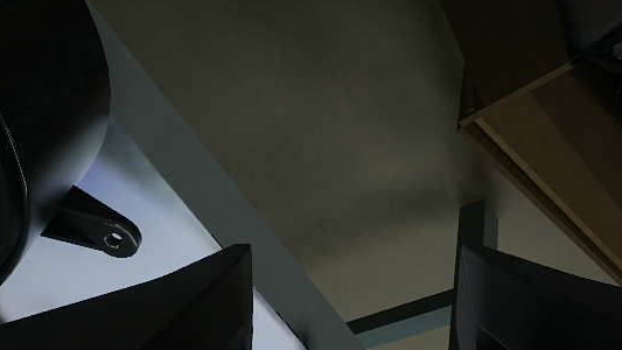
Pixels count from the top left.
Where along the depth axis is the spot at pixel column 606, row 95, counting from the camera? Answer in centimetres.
The spot at pixel column 606, row 95 sits about 86.8 cm away.

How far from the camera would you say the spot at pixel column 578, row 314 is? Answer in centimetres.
7.4 cm from the camera.

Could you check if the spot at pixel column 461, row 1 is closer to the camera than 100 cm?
Yes

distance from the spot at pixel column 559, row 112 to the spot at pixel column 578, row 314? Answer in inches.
I get 27.1 in.

